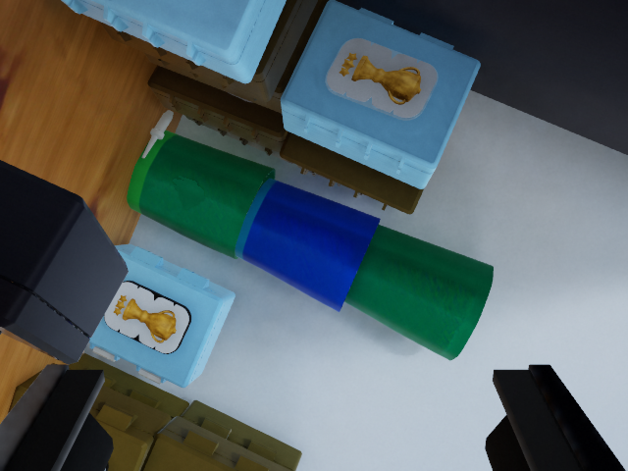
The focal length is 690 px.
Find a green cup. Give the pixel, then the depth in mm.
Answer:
(441, 296), 584 mm

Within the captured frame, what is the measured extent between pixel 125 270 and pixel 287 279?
307 millimetres

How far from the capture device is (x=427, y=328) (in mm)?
595

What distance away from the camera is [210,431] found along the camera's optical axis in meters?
0.641

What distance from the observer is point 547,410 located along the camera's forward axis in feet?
0.426

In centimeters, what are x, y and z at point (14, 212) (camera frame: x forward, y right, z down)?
(24.9, -10.8, -0.8)

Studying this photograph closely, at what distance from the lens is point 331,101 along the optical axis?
0.485m

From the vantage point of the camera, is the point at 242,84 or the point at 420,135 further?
the point at 420,135

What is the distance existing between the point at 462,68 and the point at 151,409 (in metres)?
0.389

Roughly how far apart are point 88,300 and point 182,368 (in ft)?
1.106

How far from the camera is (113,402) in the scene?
600 millimetres

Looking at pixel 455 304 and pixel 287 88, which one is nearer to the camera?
pixel 287 88

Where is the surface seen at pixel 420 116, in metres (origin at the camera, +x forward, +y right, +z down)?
(0.482, 0.074, -0.083)

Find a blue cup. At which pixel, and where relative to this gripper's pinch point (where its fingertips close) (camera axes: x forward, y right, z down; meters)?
(331, 235), offset (0.440, 0.018, -0.033)

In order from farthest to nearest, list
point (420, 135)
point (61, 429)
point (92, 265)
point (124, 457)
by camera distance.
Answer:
1. point (124, 457)
2. point (420, 135)
3. point (92, 265)
4. point (61, 429)

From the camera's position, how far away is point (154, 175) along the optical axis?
24.26 inches

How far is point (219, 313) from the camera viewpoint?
24.63 inches

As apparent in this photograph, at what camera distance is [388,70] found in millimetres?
486

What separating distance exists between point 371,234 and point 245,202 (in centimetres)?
11.4
